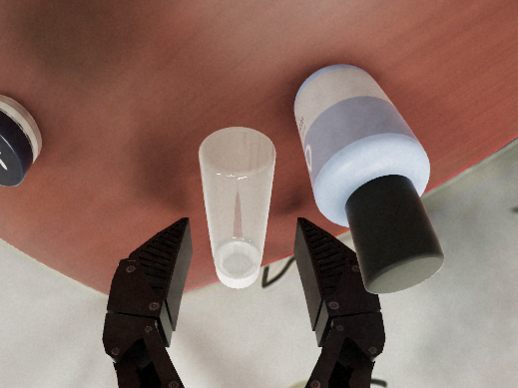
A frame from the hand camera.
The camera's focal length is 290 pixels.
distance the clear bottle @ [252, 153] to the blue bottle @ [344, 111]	50 mm.
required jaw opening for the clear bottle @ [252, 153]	34 mm.
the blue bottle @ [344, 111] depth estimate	96 mm.
